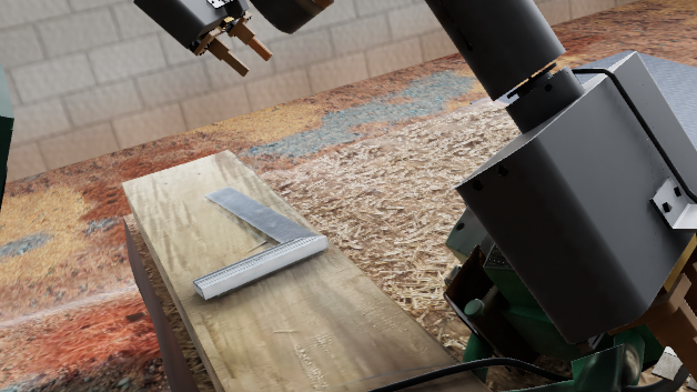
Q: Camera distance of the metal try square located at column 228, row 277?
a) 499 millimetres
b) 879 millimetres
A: b) 879 millimetres
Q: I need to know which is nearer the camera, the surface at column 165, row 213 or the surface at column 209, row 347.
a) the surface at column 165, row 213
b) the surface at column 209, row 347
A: b) the surface at column 209, row 347
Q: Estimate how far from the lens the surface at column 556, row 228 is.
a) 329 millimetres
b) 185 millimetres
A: a) 329 millimetres
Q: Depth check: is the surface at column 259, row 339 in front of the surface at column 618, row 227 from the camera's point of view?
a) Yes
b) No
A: b) No
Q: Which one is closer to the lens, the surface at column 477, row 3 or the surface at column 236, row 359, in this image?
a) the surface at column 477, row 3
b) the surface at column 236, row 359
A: a) the surface at column 477, row 3
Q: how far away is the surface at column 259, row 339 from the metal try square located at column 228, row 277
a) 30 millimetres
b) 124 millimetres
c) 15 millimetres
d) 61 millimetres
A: b) 124 millimetres
